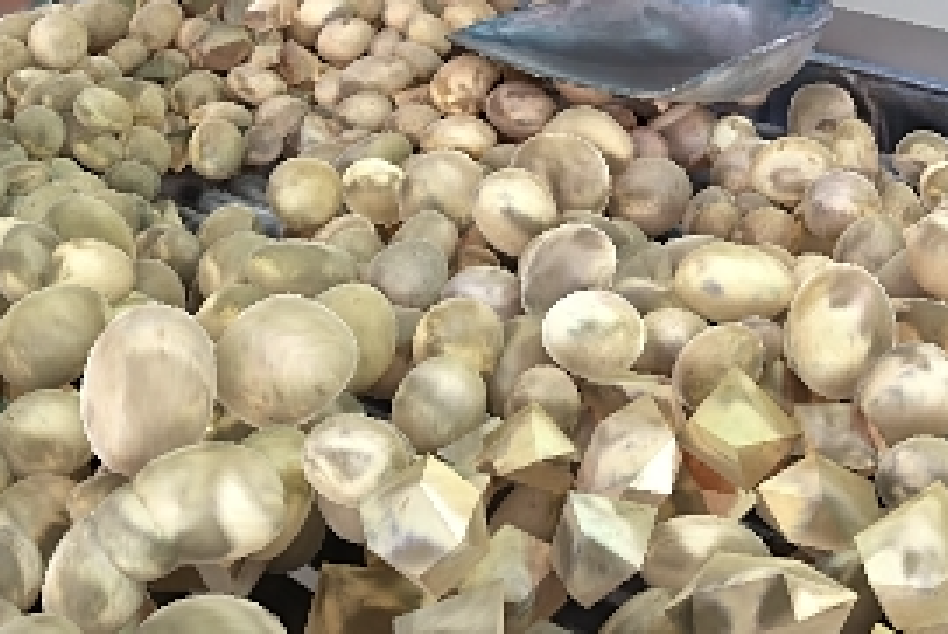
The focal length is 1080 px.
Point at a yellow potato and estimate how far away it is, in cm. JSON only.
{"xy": [816, 334], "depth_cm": 39.4}
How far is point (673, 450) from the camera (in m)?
0.351
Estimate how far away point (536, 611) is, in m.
0.337
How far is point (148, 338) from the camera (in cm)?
33.8
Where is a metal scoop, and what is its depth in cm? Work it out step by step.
Location: (683, 57)
Opposite edges: (444, 36), (818, 36)
Size in pixels = 818 - 444 = 374 px
Actual size ≈ 24.2 cm
Depth = focal length · actual size / size in pixels = 1080 · 24.2 / 374 = 69.9 cm
